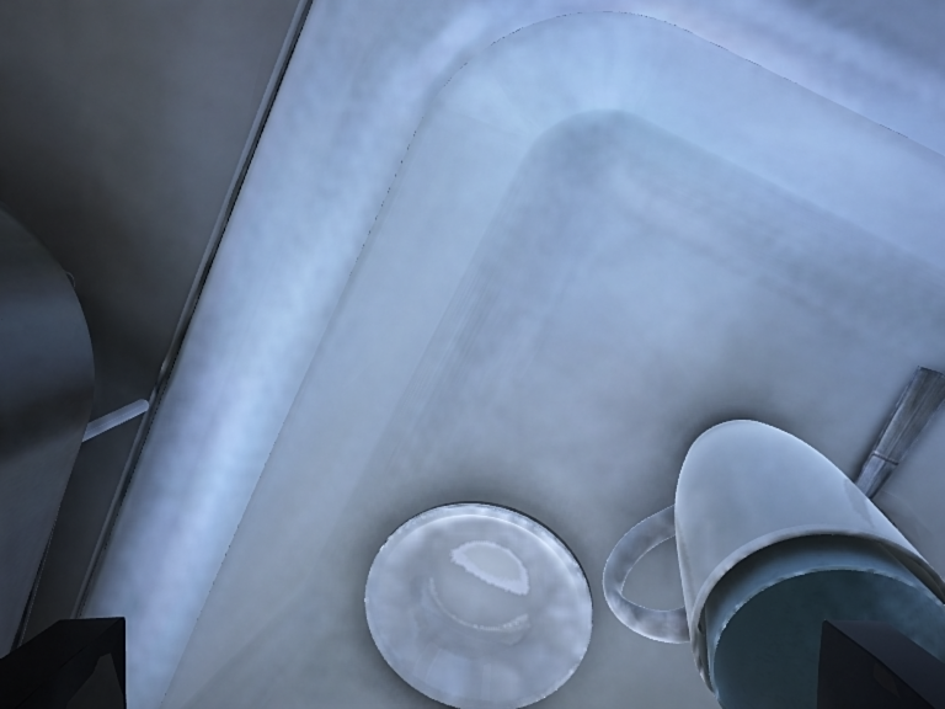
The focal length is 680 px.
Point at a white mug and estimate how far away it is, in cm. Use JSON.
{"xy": [735, 512], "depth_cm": 28.3}
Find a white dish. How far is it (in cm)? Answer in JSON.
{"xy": [513, 639], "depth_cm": 44.2}
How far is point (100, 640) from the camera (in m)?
0.072
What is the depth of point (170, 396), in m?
0.237
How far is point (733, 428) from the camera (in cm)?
36.6
